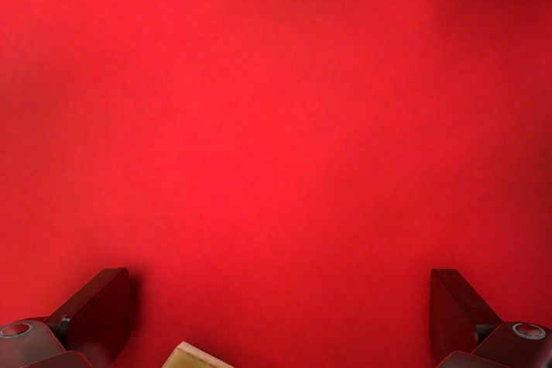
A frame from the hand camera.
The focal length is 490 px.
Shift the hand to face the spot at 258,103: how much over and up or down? 0.3 inches to the left and 2.2 inches up.
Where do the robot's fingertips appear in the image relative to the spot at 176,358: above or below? The robot's fingertips appear above the spot at 176,358 in the image.
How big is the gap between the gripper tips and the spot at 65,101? Close to 3.6 inches.
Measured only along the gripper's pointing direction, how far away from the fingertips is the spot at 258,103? Close to 0.4 inches.
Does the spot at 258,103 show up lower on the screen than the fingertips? No.
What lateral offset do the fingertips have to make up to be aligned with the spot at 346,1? Just about 0.9 inches to the right.
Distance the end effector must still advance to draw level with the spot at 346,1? Around 0.9 inches to go.
